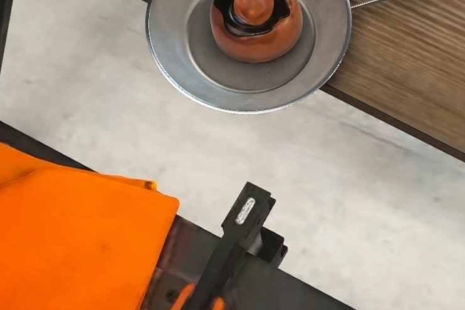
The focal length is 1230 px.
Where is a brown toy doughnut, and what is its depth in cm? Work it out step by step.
Position in the image: (250, 21)
Edges: (210, 23), (300, 8)
Size in pixels = √((300 − 210)² + (23 − 8)²) = 91 px
Real size ≈ 6.1 cm
Distance from the camera = focal length × real size / size in pixels = 1230 × 6.1 / 91 = 82.5 cm
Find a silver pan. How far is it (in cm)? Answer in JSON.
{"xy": [192, 36], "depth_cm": 84.0}
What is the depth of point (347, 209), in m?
1.54
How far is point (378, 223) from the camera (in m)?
1.53
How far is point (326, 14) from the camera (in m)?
0.84
